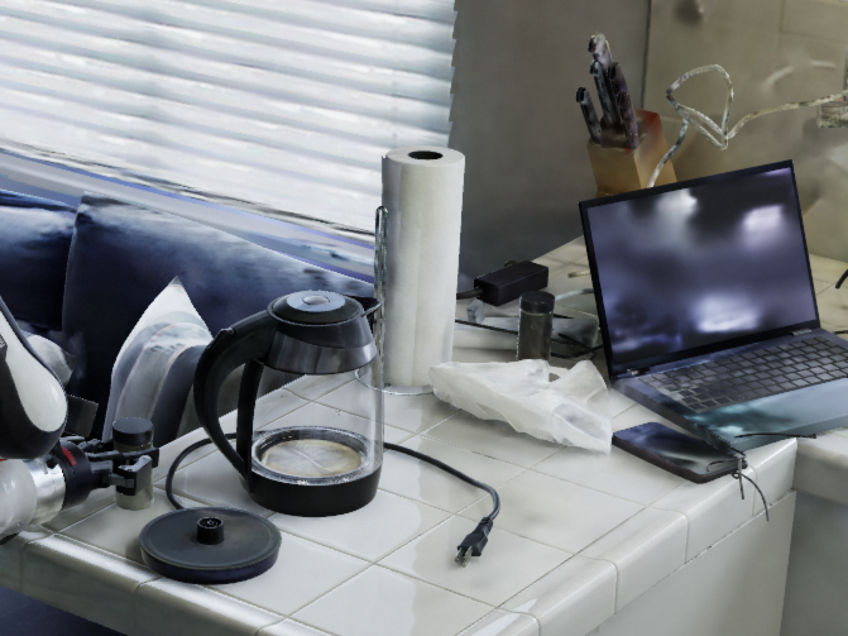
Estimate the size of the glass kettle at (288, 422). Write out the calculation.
Actual size: about 24.1 cm
Opposite edges: (288, 294), (288, 515)
Size in the image = 515 - 294 = 221 px
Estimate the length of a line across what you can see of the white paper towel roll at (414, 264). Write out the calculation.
Actual size: about 29.1 cm
Opposite edges: (407, 385), (422, 145)
Size in the image = sqrt((422 - 407)^2 + (385 - 145)^2) = 240 px
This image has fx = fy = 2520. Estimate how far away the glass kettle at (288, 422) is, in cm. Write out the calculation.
Depth = focal length * actual size / size in the image = 2520 * 24.1 / 221 = 274.8 cm
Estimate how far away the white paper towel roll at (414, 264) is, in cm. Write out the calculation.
Depth = focal length * actual size / size in the image = 2520 * 29.1 / 240 = 305.6 cm
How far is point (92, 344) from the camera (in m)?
3.987
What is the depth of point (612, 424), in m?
2.987
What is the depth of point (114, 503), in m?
2.790
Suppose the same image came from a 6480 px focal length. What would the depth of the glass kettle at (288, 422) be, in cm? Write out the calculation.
Depth = focal length * actual size / size in the image = 6480 * 24.1 / 221 = 706.6 cm
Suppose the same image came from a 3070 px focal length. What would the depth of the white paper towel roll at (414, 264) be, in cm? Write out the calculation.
Depth = focal length * actual size / size in the image = 3070 * 29.1 / 240 = 372.2 cm
